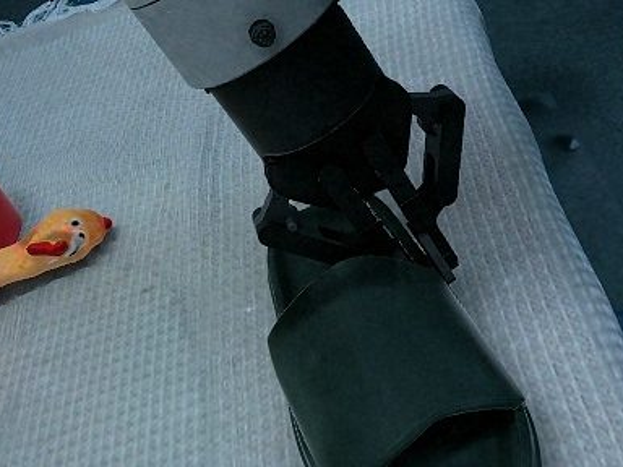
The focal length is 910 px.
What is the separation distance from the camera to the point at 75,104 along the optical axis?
2.875 ft

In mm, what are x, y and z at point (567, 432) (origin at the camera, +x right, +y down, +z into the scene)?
(127, 99, 451)

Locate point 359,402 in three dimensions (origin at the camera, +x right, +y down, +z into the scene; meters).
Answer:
(0.022, 0.079, 0.423)

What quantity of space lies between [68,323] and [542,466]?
35.3 centimetres

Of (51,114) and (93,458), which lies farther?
(51,114)

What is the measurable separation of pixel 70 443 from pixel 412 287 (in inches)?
9.69

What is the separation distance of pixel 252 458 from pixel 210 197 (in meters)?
0.24

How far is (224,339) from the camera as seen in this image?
0.58 m

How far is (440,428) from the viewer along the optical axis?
17.84 inches

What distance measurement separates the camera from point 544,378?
47.8 centimetres

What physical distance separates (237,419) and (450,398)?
161mm

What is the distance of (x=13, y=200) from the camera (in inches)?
31.08

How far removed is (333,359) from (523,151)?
24.1 cm

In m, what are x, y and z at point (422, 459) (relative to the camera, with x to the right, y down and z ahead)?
(0.054, 0.110, 0.443)

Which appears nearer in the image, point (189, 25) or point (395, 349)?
point (189, 25)

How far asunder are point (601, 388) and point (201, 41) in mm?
262

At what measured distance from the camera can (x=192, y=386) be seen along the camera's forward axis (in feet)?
1.84

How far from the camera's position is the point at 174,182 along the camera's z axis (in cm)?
72.5

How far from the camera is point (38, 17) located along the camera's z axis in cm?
107.3

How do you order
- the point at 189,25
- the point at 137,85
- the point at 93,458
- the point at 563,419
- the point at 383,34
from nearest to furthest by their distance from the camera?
the point at 189,25
the point at 563,419
the point at 93,458
the point at 383,34
the point at 137,85

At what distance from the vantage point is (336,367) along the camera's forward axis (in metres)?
0.44

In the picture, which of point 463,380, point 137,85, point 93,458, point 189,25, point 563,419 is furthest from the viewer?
point 137,85
